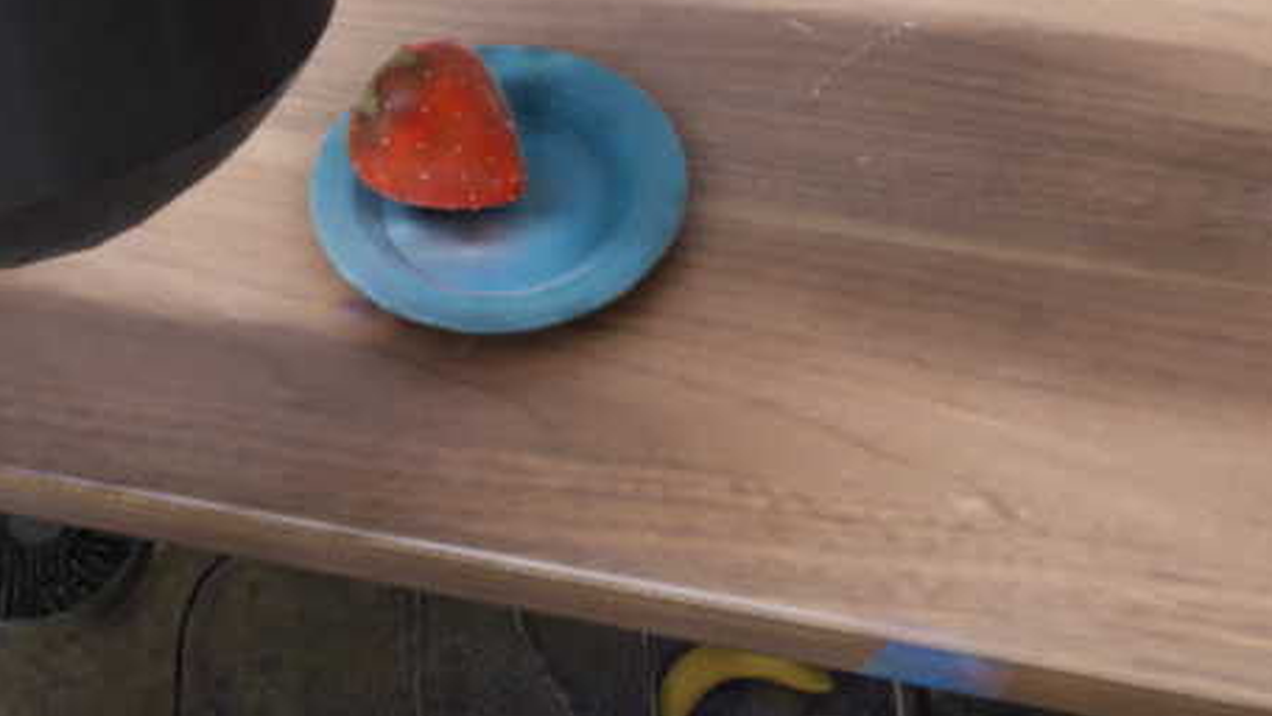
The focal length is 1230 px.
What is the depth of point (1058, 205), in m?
0.327
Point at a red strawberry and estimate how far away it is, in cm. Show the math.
Location: (423, 118)
Edge pixels: (347, 123), (514, 123)
Size in pixels = 514 - 347 = 167 px
Physical size ~ 4.2 cm
Distance from the camera = focal length * physical size / size in pixels = 1230 * 4.2 / 167 = 30.9 cm
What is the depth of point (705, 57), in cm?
36.2
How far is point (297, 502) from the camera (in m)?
0.287
